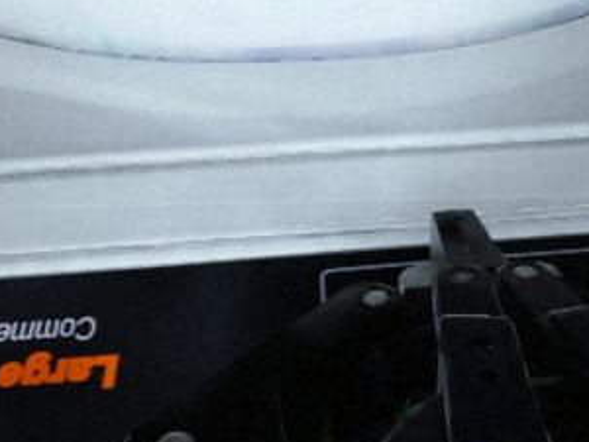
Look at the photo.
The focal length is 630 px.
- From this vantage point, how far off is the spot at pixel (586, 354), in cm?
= 8.9
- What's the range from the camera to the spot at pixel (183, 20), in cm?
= 28.3
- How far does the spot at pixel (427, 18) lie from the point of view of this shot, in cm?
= 27.6
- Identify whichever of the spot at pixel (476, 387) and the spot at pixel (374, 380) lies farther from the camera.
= spot at pixel (374, 380)
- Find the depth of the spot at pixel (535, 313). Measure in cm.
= 10.8
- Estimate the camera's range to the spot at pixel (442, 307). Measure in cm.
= 11.2
